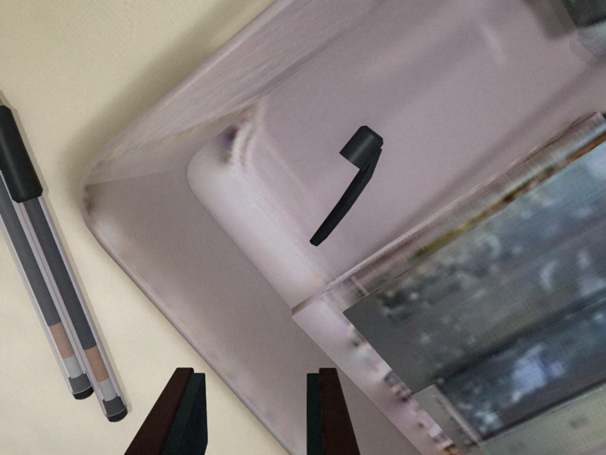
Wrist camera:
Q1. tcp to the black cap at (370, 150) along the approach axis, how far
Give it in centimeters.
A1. about 8.7 cm

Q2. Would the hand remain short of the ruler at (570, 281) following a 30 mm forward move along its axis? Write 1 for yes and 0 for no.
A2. 1

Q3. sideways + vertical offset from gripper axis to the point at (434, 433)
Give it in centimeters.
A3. 6.5 cm right / 6.0 cm down

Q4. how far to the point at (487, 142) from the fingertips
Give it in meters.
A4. about 0.139 m

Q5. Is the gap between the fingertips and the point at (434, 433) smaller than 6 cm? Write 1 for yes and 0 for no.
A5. 0

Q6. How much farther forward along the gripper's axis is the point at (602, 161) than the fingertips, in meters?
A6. about 0.057 m

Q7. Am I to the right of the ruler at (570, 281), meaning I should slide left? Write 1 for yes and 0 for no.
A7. 0

